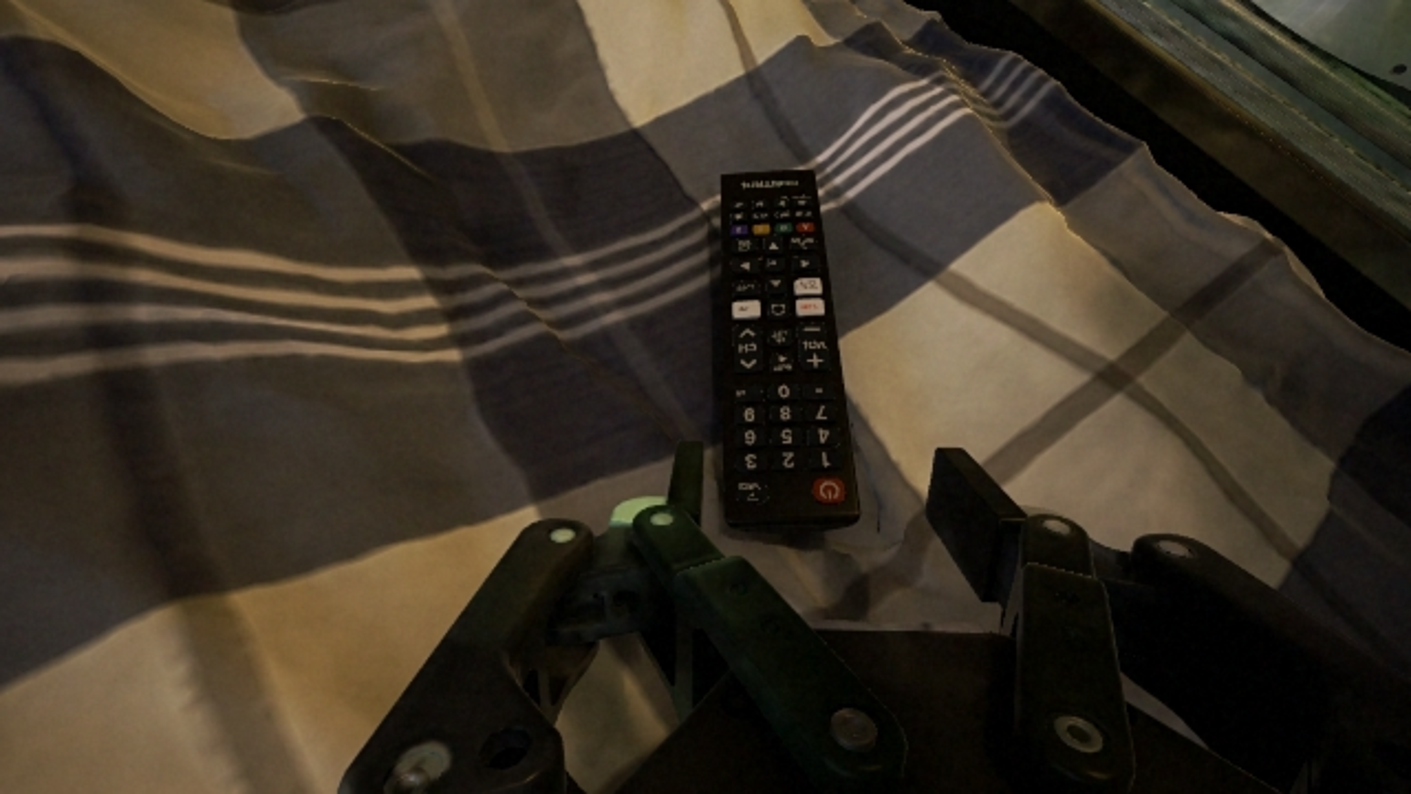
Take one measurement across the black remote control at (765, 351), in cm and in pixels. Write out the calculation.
Real span ≈ 4.1 cm
Endpoints: (723, 352), (839, 351)
Apparent span = √((839 − 723)² + (352 − 351)²) = 116 px
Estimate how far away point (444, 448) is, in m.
0.180
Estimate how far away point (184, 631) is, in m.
0.116
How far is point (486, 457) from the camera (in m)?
0.186
